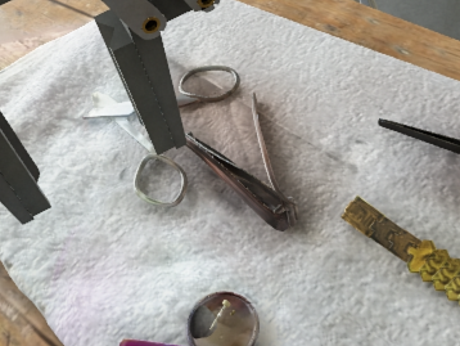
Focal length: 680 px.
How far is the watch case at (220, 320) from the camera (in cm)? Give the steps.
True span ≈ 2.7 cm
Edges: (188, 315), (259, 328)
Span in pixels = √((259 - 188)² + (328 - 315)²) = 72 px
Distance from the camera = focal length · true span / span in pixels = 680 · 2.7 / 72 = 25.5 cm
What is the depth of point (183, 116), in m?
0.318
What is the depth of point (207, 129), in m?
0.310
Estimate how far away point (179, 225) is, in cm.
28.2
